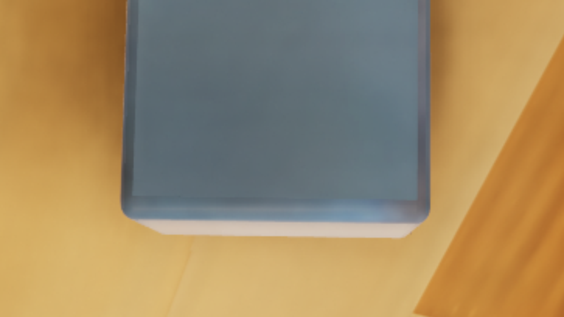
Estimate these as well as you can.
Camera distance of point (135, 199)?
around 119mm
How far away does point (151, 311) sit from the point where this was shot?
around 157mm
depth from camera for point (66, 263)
around 152mm
